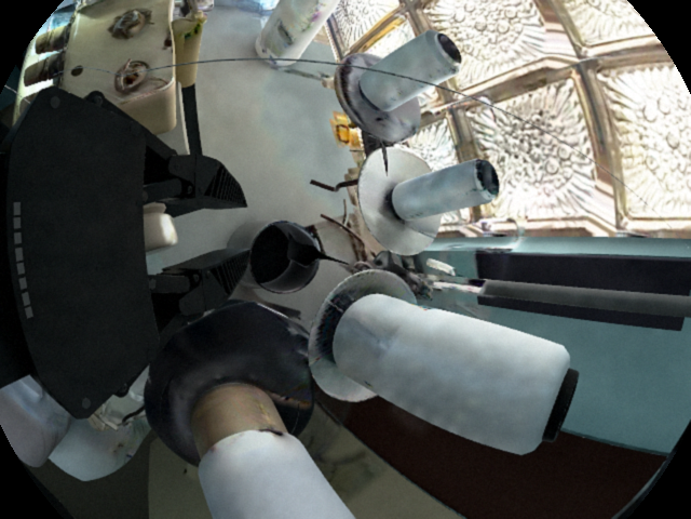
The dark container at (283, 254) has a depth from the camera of 13.2 inches.
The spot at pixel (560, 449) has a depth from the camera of 7.9 inches.
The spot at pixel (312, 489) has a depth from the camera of 3.4 inches.
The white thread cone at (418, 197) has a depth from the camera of 8.9 inches.
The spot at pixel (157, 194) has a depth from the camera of 3.3 inches.
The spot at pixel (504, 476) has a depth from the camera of 9.3 inches.
